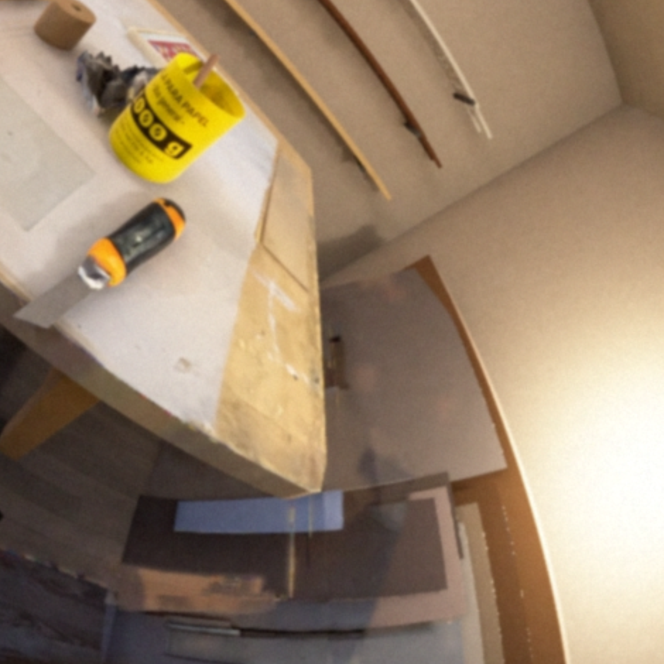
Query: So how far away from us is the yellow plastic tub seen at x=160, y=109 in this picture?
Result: 27.0 centimeters
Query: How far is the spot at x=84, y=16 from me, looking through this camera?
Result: 24.8 centimeters
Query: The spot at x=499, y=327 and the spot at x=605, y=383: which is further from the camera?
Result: the spot at x=499, y=327
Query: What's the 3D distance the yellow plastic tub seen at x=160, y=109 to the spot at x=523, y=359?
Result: 145.9 centimeters
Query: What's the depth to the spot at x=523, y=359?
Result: 135.8 centimeters
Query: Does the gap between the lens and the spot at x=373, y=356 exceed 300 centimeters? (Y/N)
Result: N
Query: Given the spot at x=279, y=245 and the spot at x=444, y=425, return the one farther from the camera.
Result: the spot at x=444, y=425
